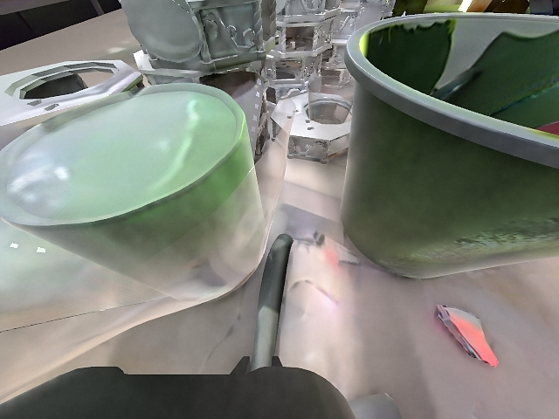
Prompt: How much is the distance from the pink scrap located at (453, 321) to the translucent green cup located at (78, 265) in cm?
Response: Approximately 25.0 centimetres

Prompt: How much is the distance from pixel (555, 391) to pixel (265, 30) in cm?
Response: Approximately 34.7 centimetres

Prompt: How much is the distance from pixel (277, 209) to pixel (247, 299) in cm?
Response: Approximately 9.2 centimetres

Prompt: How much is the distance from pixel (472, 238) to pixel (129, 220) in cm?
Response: Approximately 13.5 centimetres

